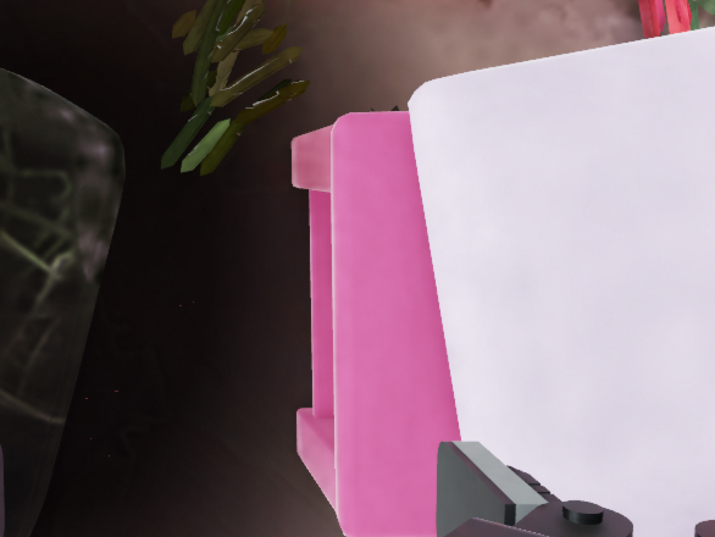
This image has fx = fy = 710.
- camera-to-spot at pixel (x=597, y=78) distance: 34.4 cm
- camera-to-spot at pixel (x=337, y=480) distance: 38.8 cm
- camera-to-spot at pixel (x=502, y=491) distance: 11.1 cm
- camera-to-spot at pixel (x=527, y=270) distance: 33.9 cm
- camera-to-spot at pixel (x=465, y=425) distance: 35.4 cm
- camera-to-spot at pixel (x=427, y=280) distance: 37.3 cm
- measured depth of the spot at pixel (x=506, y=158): 33.6 cm
